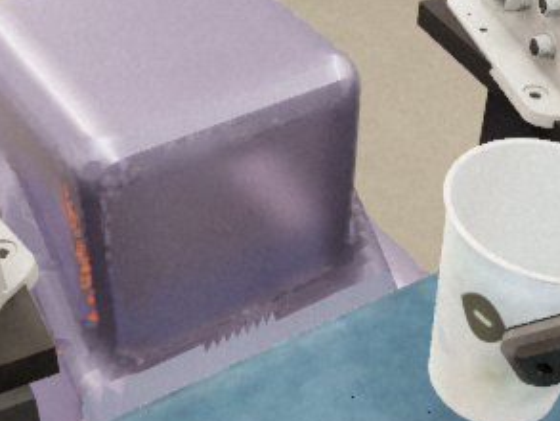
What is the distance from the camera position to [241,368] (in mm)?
534

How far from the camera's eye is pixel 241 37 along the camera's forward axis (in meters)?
0.71

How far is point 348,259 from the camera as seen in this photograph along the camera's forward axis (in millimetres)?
796

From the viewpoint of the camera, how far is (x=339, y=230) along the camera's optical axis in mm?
768

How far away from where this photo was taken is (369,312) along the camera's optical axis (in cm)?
56.3

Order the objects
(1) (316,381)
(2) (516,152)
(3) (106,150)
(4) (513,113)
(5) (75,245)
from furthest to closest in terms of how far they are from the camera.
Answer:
(4) (513,113) → (5) (75,245) → (3) (106,150) → (1) (316,381) → (2) (516,152)

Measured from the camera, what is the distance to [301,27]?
2.355 ft

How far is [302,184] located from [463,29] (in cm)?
15.6

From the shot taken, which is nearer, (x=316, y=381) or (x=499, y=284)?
(x=499, y=284)

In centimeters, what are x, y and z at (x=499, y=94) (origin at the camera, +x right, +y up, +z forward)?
(14.5, 7.6, 71.2)

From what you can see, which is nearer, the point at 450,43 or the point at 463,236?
the point at 463,236

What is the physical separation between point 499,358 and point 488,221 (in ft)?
0.20

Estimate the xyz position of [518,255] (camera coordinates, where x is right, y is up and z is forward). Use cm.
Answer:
(9.6, -1.8, 43.2)

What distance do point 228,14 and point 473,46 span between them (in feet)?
0.54

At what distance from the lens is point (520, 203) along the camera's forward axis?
0.42 meters

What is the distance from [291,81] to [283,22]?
6.2 centimetres

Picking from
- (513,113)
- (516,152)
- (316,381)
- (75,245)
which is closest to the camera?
(516,152)

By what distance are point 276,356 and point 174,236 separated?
6.34 inches

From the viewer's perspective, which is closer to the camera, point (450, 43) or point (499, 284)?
point (499, 284)

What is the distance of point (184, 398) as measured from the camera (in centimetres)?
51.9

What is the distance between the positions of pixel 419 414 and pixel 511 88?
0.855 ft

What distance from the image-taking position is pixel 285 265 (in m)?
0.76

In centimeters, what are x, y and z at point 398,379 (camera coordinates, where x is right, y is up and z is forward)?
(5.8, -8.3, 52.9)
